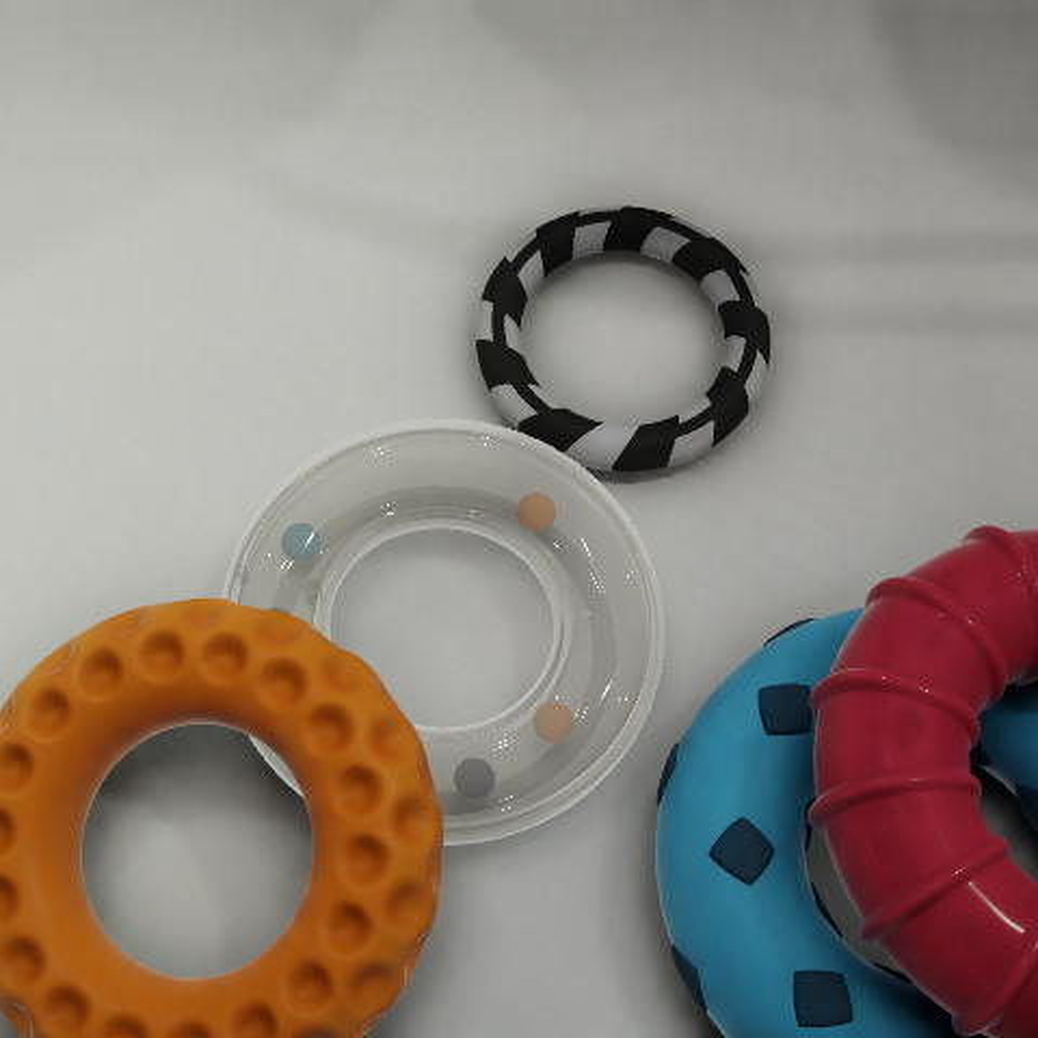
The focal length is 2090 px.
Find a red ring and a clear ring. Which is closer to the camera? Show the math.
Red ring: pixel (898, 816), depth: about 33.2 cm
Clear ring: pixel (602, 721), depth: about 37.9 cm
Compare the depths: 33.2 < 37.9
Answer: red ring
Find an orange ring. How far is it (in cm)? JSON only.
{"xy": [96, 995], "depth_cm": 35.6}
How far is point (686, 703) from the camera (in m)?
0.402
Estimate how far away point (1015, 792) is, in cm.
38.3
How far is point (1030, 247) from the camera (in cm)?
44.2
